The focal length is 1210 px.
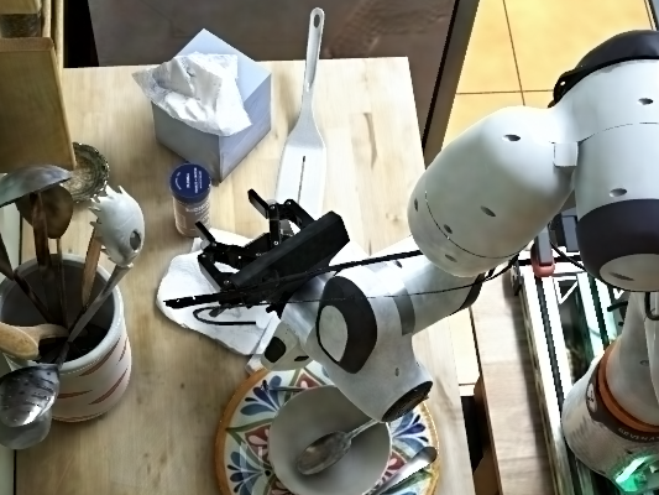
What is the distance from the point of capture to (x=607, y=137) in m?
0.927

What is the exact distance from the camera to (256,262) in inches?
51.41

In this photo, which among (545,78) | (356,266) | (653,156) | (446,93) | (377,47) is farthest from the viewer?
(545,78)

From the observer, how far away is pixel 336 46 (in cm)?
205.8

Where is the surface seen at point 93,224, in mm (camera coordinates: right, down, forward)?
(-245, -24, 1272)

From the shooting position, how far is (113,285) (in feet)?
4.380

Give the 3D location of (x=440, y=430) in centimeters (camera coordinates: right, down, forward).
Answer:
(13.7, 22.4, 148.8)

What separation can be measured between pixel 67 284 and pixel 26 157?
0.508 ft

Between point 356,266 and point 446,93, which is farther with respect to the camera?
point 446,93

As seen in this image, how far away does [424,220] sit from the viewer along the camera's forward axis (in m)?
1.038

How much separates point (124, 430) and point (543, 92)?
169.4 centimetres

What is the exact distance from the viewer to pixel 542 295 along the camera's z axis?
1617 millimetres

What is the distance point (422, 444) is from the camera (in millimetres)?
1462

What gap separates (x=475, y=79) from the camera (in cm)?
287.1

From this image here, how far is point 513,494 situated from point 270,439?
13.17 inches

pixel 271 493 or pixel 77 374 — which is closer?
pixel 77 374

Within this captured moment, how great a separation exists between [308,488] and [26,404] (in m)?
0.361
